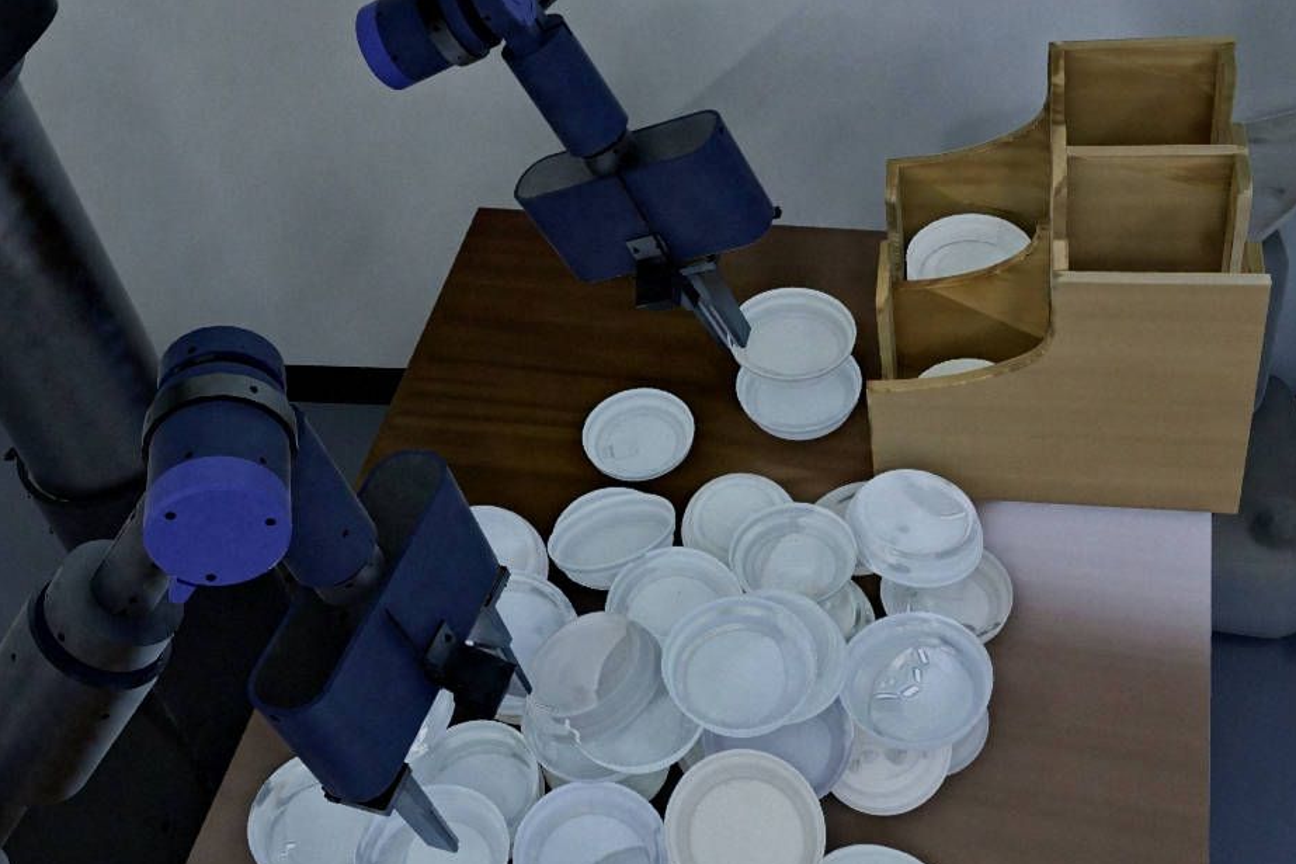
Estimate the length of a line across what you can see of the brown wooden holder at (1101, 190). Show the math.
Real size ≈ 31.0 cm
Edges: (1059, 504), (1085, 40)
Size in the image = √((1085 − 1059)² + (504 − 40)²) = 465 px
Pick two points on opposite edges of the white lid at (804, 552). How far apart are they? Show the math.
Real size ≈ 8.1 cm
Edges: (731, 539), (856, 562)
Size in the image = √((856 − 731)² + (562 − 539)²) = 127 px
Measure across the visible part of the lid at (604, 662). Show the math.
Real size ≈ 8.9 cm
Edges: (537, 730), (643, 625)
Size in the image = √((643 − 537)² + (730 − 625)²) = 149 px
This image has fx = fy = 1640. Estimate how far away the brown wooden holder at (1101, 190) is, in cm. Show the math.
Depth = focal length × real size ÷ size in the image = 1640 × 31.0 ÷ 465 = 109.3 cm
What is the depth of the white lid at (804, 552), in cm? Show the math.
Depth = focal length × real size ÷ size in the image = 1640 × 8.1 ÷ 127 = 104.6 cm
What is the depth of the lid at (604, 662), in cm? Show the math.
Depth = focal length × real size ÷ size in the image = 1640 × 8.9 ÷ 149 = 98.0 cm
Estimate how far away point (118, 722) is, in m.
0.77
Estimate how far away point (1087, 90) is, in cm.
112.5
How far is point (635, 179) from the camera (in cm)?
106.8
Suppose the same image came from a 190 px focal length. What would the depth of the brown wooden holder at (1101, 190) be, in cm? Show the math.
Depth = focal length × real size ÷ size in the image = 190 × 31.0 ÷ 465 = 12.7 cm
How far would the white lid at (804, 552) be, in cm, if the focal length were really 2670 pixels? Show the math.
Depth = focal length × real size ÷ size in the image = 2670 × 8.1 ÷ 127 = 170.3 cm
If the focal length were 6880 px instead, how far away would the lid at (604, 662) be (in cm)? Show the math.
Depth = focal length × real size ÷ size in the image = 6880 × 8.9 ÷ 149 = 411.0 cm
